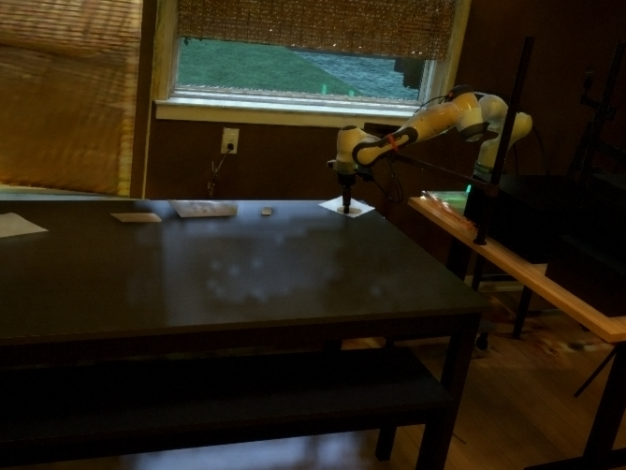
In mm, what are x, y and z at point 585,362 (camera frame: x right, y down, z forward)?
(1333, 625, 4081)

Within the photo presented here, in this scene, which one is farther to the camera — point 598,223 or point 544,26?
point 544,26

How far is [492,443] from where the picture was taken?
331.3cm

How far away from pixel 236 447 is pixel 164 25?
1.730 m

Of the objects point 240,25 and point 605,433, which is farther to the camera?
point 240,25

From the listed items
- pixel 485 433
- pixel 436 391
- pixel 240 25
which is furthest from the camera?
pixel 240 25

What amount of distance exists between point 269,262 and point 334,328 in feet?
1.234

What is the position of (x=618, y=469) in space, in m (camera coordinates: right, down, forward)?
(1.201, 0.920, 3.268)

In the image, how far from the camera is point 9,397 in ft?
7.780

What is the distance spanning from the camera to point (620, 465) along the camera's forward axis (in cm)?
308.5

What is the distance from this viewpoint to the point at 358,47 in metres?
3.889

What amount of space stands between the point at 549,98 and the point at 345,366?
7.423 feet

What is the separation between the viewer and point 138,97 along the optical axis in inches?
141.32

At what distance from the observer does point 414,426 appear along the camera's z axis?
10.978ft

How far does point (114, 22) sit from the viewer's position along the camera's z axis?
3448 mm

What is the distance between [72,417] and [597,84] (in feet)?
10.904

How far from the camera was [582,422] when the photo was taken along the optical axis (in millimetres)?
3556

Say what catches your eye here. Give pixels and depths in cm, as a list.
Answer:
- white paper sheet (336, 202): 345.8 cm
- flat white packet (182, 211): 305.8 cm
